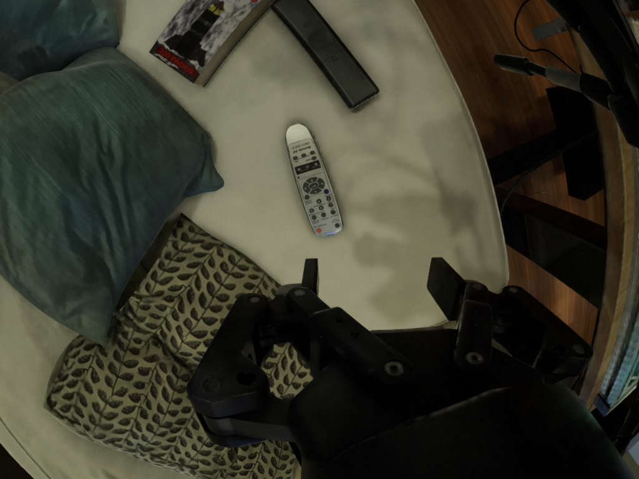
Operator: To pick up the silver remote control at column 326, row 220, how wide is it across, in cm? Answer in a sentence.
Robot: The silver remote control at column 326, row 220 measures 4.6 cm across.
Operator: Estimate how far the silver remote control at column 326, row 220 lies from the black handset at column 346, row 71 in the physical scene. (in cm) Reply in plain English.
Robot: Straight-line distance, the black handset at column 346, row 71 to the silver remote control at column 326, row 220: 20.9 cm.
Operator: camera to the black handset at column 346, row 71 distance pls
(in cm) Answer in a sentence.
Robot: The black handset at column 346, row 71 has a depth from the camera of 32.1 cm.
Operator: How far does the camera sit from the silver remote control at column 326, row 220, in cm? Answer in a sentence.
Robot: From where the picture was taken, the silver remote control at column 326, row 220 is about 40.4 cm away.
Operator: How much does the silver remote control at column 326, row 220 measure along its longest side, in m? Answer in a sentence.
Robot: Judging from the image, the silver remote control at column 326, row 220 is about 0.167 m long.
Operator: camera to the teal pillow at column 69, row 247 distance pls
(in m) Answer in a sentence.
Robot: Relative to the camera, the teal pillow at column 69, row 247 sits at a depth of 0.242 m.
